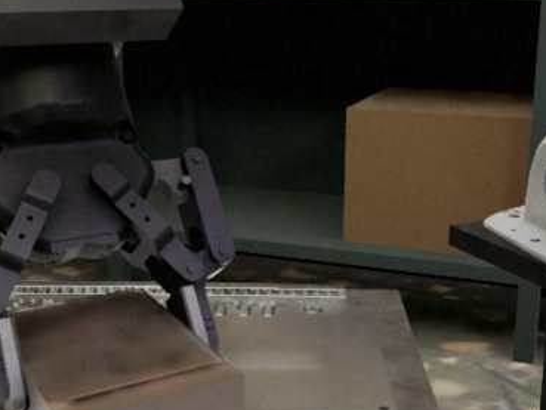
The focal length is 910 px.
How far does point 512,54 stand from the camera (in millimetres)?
2141

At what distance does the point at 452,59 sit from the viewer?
86.37 inches

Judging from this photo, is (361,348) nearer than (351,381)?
No

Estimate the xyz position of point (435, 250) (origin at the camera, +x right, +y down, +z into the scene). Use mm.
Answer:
(342, 96, 1913)

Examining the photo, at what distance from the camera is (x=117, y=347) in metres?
0.39

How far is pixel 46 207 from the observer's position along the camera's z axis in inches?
15.41

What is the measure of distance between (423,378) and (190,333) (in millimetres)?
117

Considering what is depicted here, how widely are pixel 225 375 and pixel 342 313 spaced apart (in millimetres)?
162

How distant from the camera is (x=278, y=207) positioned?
2.26 m

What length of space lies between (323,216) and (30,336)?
70.75 inches

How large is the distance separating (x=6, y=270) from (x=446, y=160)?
155.6cm

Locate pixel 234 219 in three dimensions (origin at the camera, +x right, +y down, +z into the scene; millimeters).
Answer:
(-91, 35, 2151)

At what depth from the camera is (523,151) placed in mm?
1801

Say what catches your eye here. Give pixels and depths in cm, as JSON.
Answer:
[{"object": "brown block", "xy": [130, 376], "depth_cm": 35.9}]

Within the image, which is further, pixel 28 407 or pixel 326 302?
pixel 326 302

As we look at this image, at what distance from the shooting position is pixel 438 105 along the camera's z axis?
6.364ft

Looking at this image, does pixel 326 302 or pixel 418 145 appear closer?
pixel 326 302

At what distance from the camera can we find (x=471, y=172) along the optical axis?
184.7 centimetres
